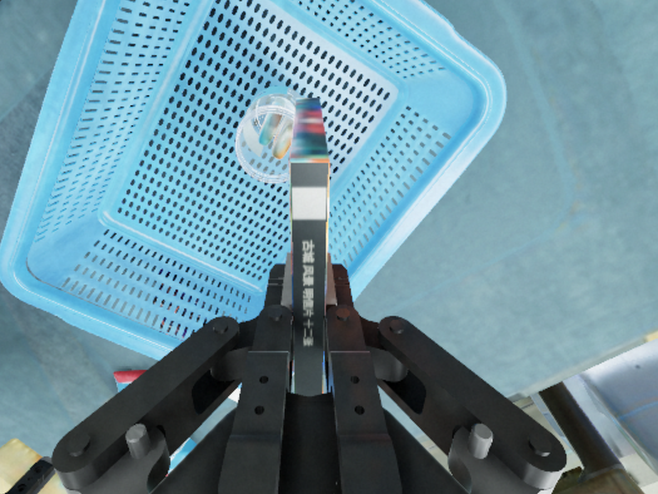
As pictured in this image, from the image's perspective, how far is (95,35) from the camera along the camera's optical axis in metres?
0.207

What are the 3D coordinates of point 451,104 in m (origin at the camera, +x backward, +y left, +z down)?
(-0.275, -0.090, -0.109)

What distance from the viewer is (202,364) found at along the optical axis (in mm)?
119

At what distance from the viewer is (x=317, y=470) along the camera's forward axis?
0.318 ft

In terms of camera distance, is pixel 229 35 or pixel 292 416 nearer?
pixel 292 416

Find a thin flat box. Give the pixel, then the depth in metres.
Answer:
[313, 268], 0.133 metres

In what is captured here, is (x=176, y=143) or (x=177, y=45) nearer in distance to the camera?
(x=177, y=45)

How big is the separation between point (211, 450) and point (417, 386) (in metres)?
0.072

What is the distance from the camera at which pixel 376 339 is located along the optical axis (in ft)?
0.450

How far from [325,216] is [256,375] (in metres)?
0.051

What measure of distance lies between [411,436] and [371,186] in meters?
0.250

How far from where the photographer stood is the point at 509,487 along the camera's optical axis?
0.339ft

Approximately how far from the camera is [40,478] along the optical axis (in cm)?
33.1

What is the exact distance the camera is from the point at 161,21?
25.6cm

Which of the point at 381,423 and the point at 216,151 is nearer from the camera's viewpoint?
the point at 381,423

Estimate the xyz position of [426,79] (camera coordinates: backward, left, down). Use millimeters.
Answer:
(-284, -75, -133)

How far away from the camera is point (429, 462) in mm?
101

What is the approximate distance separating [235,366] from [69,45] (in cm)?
22.1
